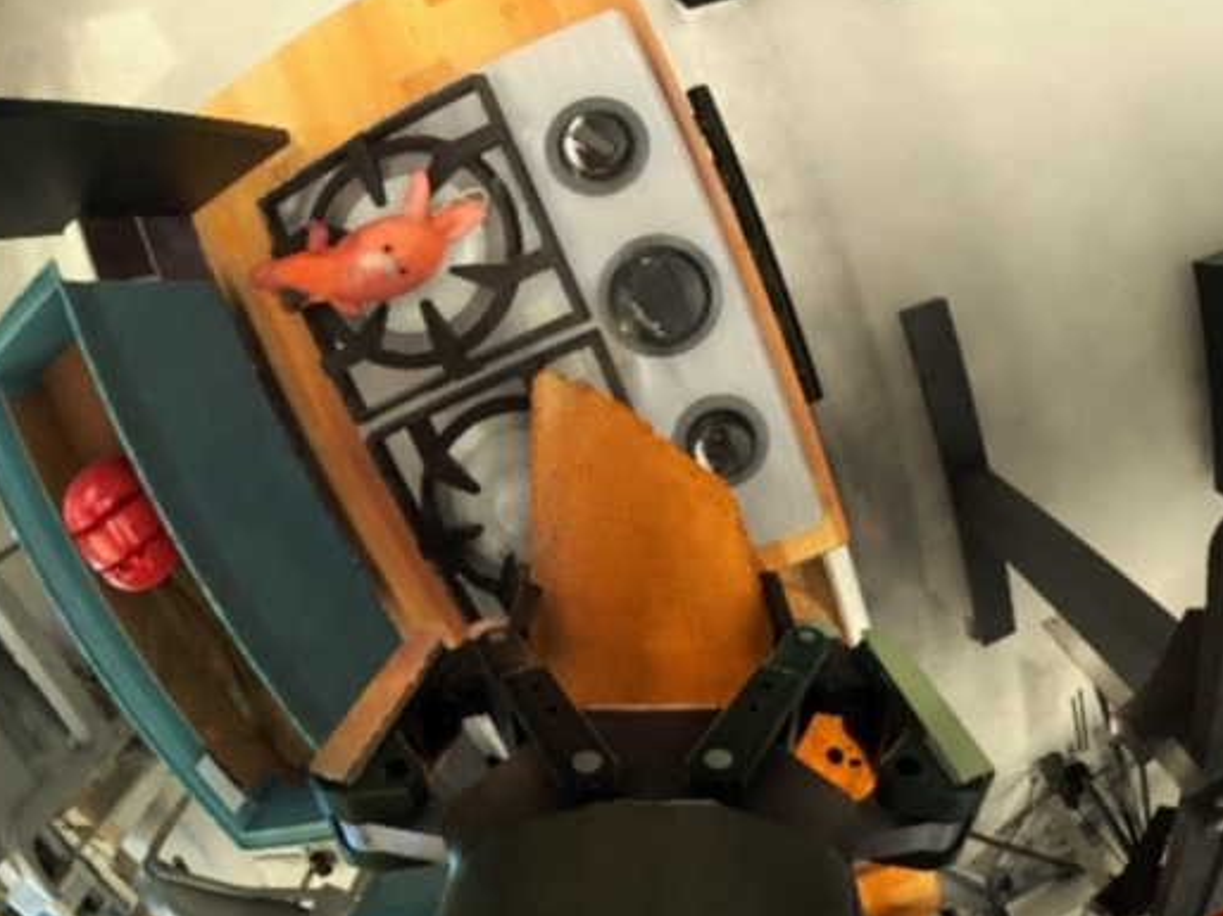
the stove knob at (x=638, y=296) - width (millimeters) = 49
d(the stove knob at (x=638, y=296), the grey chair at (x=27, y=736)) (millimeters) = 1053
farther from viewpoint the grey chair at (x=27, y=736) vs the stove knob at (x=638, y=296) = grey chair
